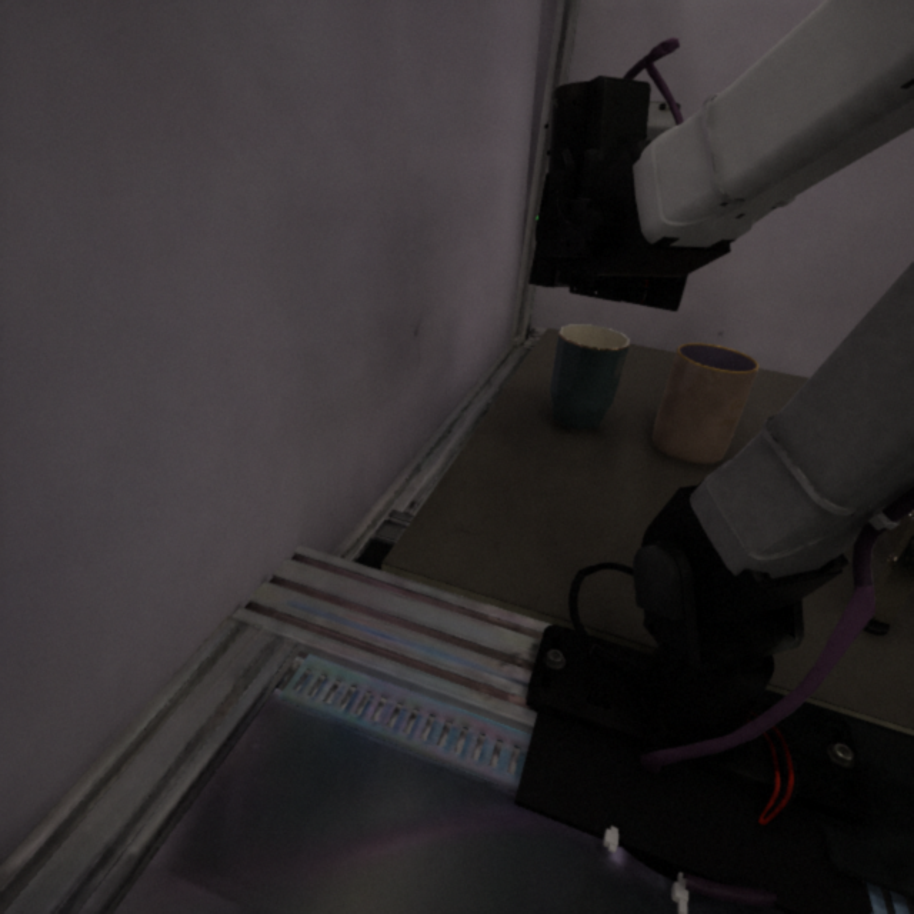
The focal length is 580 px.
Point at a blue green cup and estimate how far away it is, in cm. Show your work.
Location: (593, 374)
Edge pixels: (576, 429), (596, 325)
Apparent size = sqrt((596 - 576)^2 + (429 - 325)^2) = 106 px
True size ≈ 13.2 cm
Distance from the camera = focal length * true size / apparent size = 580 * 13.2 / 106 = 72.2 cm
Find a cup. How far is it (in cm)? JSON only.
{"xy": [700, 397], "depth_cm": 62.4}
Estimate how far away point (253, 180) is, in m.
0.34
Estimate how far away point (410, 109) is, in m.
0.52
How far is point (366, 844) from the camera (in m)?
0.30
